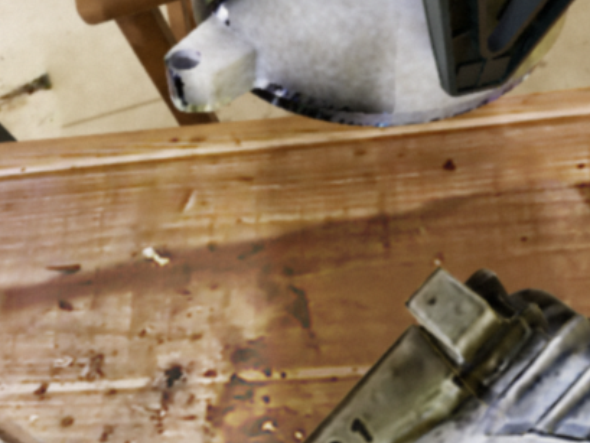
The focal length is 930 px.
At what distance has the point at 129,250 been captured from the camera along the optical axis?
0.38 metres

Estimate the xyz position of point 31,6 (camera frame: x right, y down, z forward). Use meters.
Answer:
(-0.398, -0.324, 1.390)

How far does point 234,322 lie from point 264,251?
0.03 meters

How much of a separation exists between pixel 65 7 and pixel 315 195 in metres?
1.10

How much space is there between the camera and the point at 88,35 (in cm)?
134.9

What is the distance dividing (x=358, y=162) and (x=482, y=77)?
18.7 cm

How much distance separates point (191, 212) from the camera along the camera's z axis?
38.5cm

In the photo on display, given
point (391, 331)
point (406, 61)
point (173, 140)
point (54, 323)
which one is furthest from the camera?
point (173, 140)

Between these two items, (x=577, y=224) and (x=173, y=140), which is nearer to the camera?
(x=577, y=224)

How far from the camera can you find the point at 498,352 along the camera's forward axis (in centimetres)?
21.0

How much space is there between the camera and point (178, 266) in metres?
0.38

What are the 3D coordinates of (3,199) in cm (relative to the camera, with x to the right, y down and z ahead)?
(-12.9, -1.0, 40.7)

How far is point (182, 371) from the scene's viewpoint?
0.36 metres

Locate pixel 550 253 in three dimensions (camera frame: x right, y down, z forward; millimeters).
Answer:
(95, 12, 350)

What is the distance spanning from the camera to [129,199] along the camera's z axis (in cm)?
39.4

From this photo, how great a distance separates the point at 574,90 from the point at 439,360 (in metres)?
0.21

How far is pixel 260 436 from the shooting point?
34.3 centimetres

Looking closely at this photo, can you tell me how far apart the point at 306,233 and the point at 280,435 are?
0.08 meters

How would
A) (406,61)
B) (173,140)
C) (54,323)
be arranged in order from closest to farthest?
(406,61) < (54,323) < (173,140)

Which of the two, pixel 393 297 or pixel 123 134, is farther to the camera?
pixel 123 134

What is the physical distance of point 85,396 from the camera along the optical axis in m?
0.36

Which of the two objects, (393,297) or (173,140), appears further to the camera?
(173,140)

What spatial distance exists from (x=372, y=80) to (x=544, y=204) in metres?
0.18
